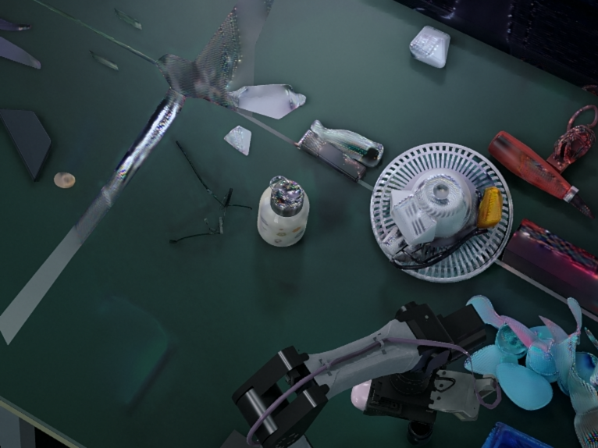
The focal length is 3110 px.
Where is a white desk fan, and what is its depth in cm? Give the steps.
Position in the image: (425, 222)
Endpoints: (441, 143), (441, 282)
Size in pixels = 282 - 143 = 139 px
Physical size ≈ 21.3 cm
Depth = focal length × physical size / size in pixels = 3110 × 21.3 / 139 = 476.6 cm
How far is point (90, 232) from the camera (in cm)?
467.0
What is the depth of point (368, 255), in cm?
469.5
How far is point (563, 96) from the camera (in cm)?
483.5
